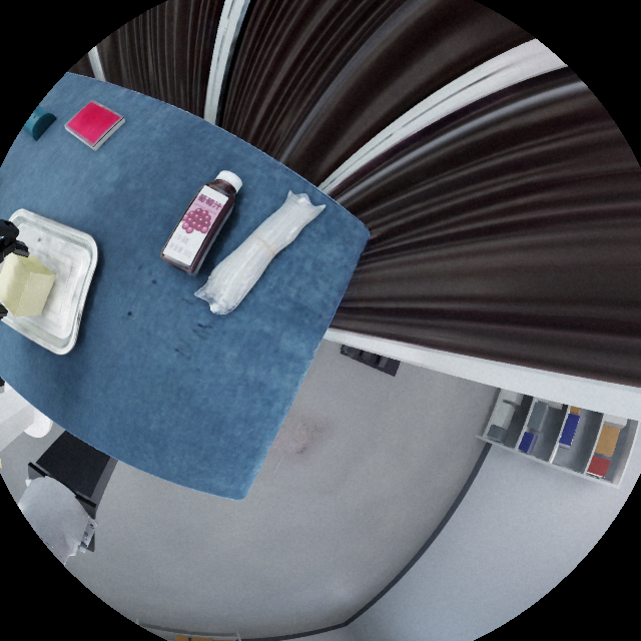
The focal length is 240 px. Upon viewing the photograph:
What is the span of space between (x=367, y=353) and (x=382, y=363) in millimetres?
133

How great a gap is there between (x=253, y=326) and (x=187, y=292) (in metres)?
0.112

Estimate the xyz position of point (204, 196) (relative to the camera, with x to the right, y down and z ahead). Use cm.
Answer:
(-15.3, -16.4, 27.1)

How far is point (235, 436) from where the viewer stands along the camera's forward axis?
0.356 meters

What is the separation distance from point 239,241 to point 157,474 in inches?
16.39

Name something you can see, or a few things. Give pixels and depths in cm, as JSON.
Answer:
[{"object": "dark juice bottle", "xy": [179, 251], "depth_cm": 26.5}]

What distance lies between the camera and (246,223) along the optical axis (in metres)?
0.345

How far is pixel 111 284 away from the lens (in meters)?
0.263

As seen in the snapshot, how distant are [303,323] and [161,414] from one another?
27.5cm

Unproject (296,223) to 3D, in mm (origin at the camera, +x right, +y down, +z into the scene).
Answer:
(-37, -150, 360)

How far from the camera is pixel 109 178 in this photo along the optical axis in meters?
0.238

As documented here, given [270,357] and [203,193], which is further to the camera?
[270,357]

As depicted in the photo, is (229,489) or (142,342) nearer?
(142,342)

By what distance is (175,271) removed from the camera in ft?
1.005

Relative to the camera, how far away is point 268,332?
372 mm

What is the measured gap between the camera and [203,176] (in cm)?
30.8

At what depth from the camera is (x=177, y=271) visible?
308mm
